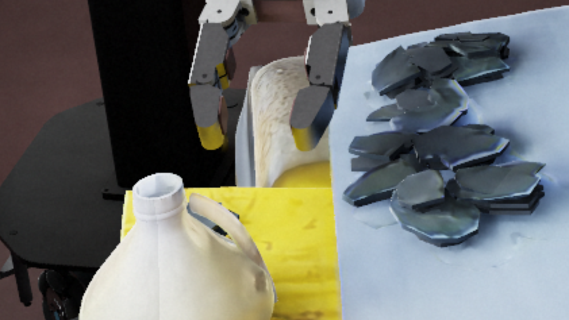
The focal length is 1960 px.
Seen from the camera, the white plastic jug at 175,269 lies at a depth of 1.6 m.
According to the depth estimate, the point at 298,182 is 1.9 m from the camera.
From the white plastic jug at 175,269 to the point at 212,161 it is 1.3 m.
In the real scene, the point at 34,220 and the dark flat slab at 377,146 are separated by 1.2 m, point to point.
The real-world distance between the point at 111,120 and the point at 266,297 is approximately 1.3 m.
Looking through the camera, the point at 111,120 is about 2.9 m away.
